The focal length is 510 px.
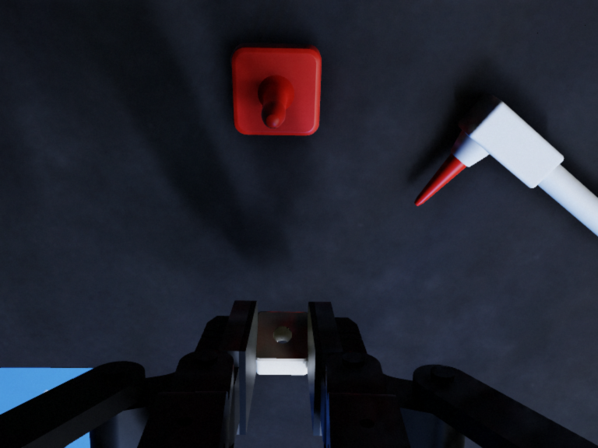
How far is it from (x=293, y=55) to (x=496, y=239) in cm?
9.5

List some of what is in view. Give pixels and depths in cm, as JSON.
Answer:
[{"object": "red peg", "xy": [262, 82], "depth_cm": 14.4}, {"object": "white stick", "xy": [521, 153], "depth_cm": 14.9}]

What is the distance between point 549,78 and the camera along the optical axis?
0.152 metres

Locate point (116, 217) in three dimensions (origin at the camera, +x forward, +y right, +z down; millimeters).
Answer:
(172, -62, -2)

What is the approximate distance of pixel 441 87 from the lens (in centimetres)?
15.3

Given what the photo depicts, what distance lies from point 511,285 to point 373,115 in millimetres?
84

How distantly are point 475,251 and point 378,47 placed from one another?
79mm

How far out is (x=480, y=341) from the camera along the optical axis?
0.199 metres

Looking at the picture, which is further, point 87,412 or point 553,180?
point 553,180

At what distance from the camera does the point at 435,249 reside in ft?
0.588

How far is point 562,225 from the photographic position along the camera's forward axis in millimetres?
175

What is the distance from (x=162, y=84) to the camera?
0.152 metres

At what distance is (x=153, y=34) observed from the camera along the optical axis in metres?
0.145

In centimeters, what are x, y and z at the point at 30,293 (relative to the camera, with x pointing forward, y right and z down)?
(18.6, -9.8, 2.6)

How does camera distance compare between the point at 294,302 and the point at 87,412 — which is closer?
the point at 87,412

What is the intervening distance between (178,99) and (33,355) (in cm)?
12.1

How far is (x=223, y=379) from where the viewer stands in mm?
104

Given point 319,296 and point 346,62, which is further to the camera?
point 319,296
